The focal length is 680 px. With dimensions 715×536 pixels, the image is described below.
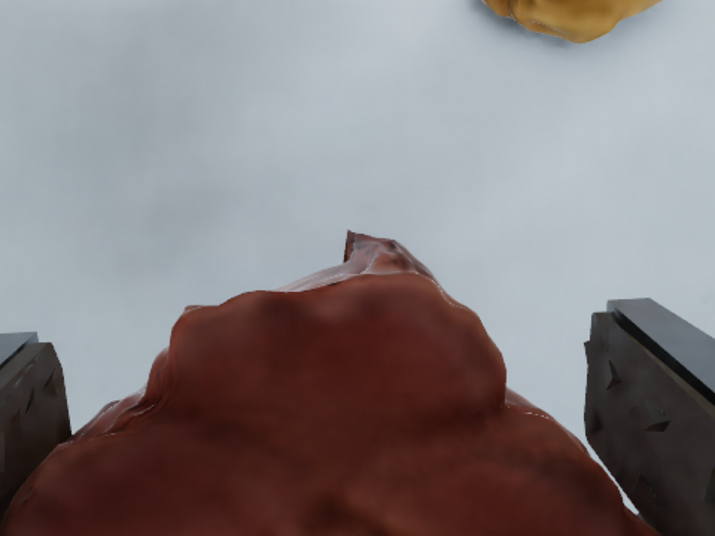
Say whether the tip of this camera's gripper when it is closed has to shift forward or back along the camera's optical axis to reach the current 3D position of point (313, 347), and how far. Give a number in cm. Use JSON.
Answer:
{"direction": "back", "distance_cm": 1.8}

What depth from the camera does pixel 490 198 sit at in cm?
16.8

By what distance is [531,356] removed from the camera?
182mm

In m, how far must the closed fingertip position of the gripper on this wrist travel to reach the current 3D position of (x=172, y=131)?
0.10

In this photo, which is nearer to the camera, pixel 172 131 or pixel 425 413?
pixel 425 413

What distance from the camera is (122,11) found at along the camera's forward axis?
0.15 metres

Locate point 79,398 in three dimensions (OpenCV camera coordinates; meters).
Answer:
(-0.073, 0.034, 0.176)

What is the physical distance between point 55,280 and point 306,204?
65 mm

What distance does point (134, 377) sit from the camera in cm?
17.5

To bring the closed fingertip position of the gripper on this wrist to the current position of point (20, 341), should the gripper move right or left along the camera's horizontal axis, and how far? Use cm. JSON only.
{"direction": "left", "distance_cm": 3.1}

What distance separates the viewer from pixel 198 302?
17.0 centimetres

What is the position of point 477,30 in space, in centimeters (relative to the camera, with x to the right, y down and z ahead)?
(2.7, -5.4, 15.5)

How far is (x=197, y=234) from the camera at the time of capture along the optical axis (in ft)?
0.54

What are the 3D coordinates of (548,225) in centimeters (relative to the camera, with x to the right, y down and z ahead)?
(4.8, -1.1, 17.1)

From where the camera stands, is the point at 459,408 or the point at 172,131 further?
the point at 172,131

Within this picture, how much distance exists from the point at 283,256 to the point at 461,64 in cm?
6.2

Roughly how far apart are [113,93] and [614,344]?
128mm

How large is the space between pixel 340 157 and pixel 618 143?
0.07 meters

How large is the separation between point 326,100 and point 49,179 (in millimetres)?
68

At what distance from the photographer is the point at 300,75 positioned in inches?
6.10

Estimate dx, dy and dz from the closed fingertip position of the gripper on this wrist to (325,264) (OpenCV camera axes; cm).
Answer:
(-0.5, -1.4, 9.8)

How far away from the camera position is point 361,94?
15.7 centimetres

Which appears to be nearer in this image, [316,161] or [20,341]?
[20,341]

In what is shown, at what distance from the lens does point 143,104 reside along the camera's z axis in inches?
6.07

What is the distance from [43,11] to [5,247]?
0.06 m
